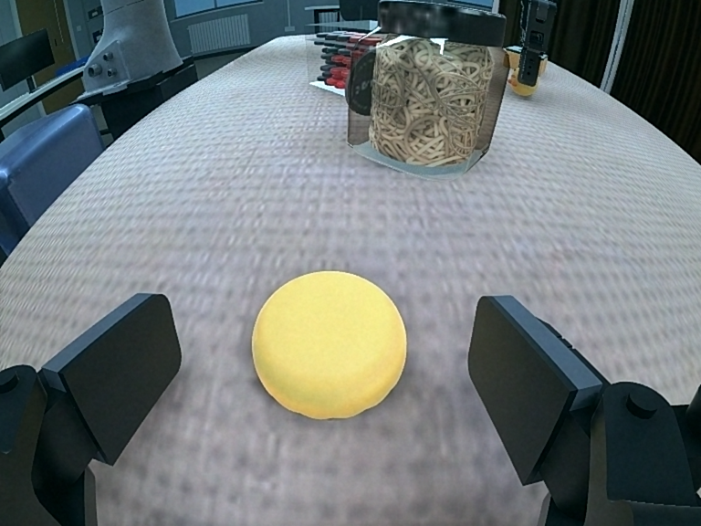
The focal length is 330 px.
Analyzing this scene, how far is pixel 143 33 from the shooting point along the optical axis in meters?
0.361

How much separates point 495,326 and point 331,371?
4.0 centimetres

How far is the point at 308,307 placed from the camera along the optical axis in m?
0.089

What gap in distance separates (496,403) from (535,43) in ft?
1.114

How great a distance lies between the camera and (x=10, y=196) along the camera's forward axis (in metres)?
0.212

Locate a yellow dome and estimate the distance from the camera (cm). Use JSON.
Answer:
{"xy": [309, 327], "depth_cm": 8.4}

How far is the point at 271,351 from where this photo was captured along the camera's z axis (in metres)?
0.081

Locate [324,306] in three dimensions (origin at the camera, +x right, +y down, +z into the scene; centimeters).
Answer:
(-0.7, 1.2, 8.9)

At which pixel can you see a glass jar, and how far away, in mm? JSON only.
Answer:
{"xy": [460, 87], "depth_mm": 121}

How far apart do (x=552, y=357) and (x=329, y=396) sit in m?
0.053

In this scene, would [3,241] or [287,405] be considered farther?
[3,241]

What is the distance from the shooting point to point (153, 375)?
6.2 centimetres

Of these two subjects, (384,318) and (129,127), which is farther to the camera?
(129,127)

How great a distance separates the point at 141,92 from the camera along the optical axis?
41.3 cm

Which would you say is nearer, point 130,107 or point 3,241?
point 3,241

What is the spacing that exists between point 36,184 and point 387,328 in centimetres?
42.4

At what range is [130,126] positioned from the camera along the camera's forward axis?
0.455 metres

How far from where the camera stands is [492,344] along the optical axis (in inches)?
2.43

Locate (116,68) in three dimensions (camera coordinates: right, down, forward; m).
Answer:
(-0.393, -0.325, 0.378)
